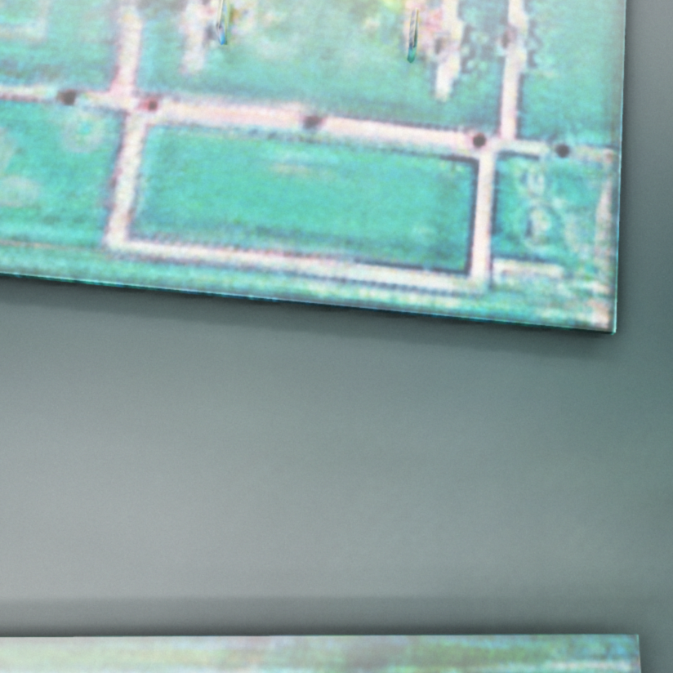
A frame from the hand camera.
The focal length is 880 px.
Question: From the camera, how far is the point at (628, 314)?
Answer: 14.8 centimetres.

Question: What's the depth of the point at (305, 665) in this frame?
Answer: 11.9 centimetres.

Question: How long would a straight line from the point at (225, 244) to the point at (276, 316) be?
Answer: 1.4 centimetres.

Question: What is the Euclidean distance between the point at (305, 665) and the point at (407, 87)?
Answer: 9.5 centimetres.

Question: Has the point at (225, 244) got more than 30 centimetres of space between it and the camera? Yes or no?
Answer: No.

